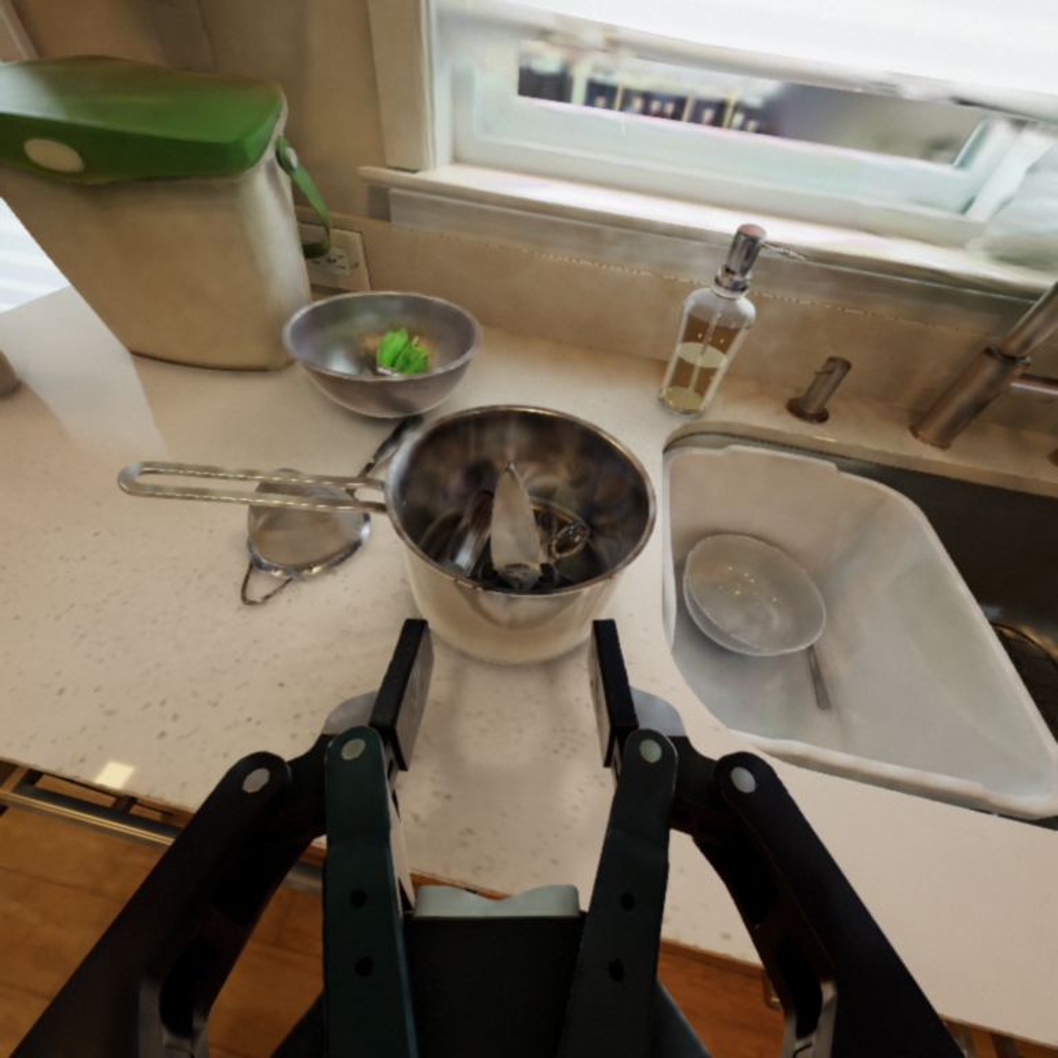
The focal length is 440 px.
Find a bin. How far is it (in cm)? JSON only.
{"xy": [108, 178], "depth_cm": 35.4}
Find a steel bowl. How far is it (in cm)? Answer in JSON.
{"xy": [361, 324], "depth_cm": 52.4}
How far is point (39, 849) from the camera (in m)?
0.909
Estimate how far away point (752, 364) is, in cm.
61.7
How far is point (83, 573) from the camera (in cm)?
32.7
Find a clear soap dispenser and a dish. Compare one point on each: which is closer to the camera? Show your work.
Clear soap dispenser: at (710, 316), depth ≈ 45.1 cm
Dish: at (762, 588), depth ≈ 61.9 cm
Compare the depths: 45.1 < 61.9
Closer: clear soap dispenser
